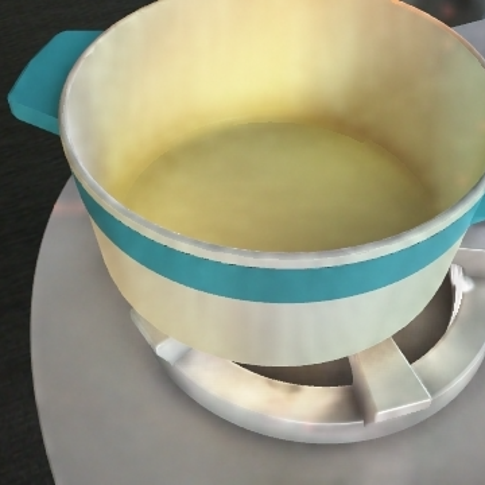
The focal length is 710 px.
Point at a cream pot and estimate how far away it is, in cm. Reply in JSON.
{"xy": [189, 132], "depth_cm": 27.3}
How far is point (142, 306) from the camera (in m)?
0.207
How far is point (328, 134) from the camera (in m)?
0.274
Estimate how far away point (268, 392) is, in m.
0.221
